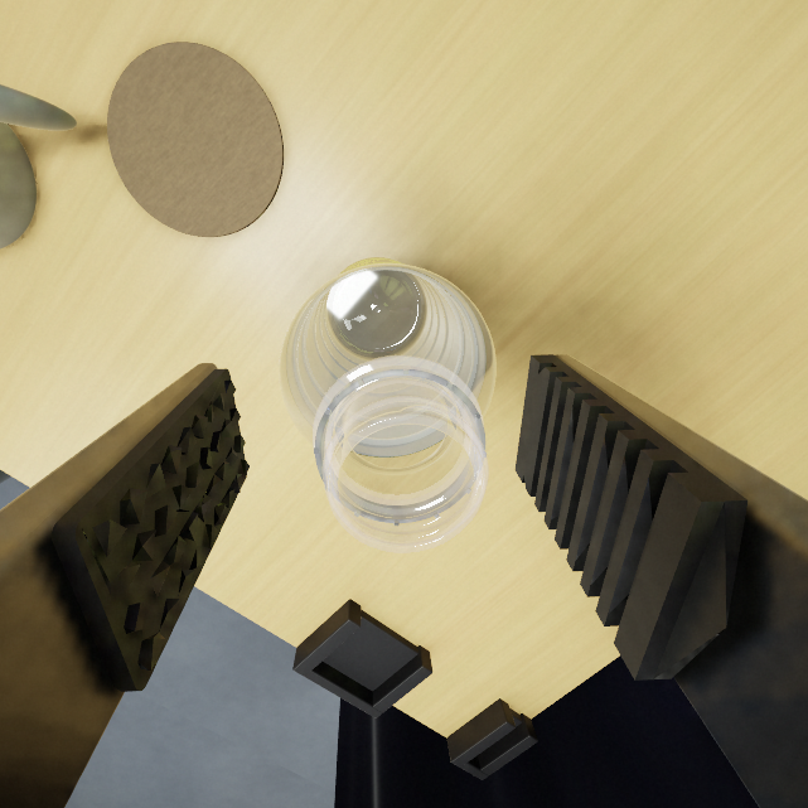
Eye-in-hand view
From the camera, how far is the brown round coaster seen at <183, 172>? No need to be exact. Answer: 24 cm.
Set the gripper width for the brown round coaster seen at <183, 172>: how wide is it? No need to be exact. Answer: 10 cm.
